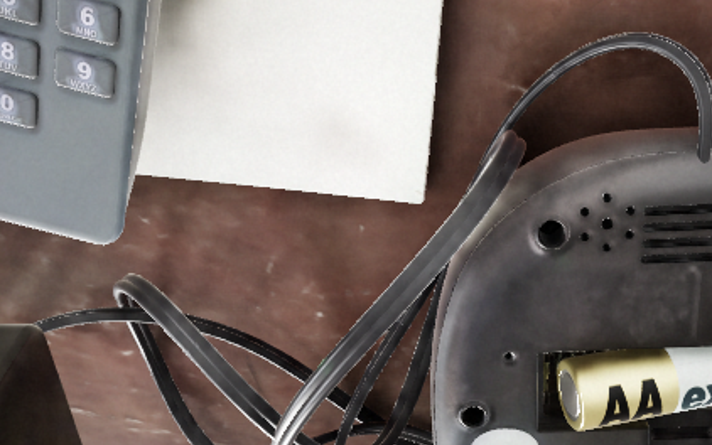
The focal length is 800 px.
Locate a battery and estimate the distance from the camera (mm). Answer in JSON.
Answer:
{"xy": [584, 390], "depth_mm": 141}

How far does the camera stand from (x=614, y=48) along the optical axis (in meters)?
0.14

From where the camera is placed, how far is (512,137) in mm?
141

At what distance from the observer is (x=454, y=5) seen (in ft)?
0.53

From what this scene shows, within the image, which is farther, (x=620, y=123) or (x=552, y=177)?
(x=620, y=123)

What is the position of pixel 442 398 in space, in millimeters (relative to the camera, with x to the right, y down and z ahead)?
(17, 35, 155)

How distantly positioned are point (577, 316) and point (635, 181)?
27 mm

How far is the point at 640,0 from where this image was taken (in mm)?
156

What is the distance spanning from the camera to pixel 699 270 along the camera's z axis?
0.14 meters

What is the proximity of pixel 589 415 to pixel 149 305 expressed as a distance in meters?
0.08

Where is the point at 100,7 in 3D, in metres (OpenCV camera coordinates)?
(-0.042, -0.035, 0.137)

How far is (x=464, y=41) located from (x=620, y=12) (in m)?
0.03

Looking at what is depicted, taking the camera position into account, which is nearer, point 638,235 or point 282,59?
point 638,235

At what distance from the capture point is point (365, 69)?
0.16 meters

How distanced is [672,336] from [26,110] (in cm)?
12.3

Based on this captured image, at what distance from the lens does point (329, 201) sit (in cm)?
18.6

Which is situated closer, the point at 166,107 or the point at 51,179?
the point at 51,179

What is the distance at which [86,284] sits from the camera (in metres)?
0.21
